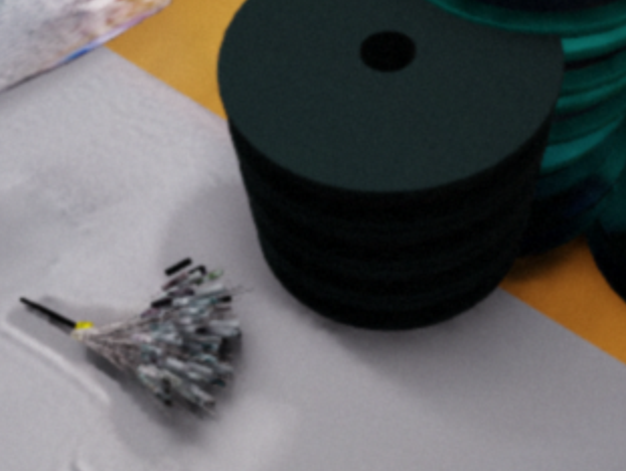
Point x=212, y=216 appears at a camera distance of 24.4 centimeters.
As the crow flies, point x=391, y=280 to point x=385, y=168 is 4.3 centimeters.
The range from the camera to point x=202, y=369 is 19.8 centimeters.
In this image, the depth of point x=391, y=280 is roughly 20.1 centimeters.
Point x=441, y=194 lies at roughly 16.5 centimeters from the camera.
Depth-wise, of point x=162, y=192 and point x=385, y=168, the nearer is point x=385, y=168.
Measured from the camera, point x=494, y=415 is 20.3 centimeters away.
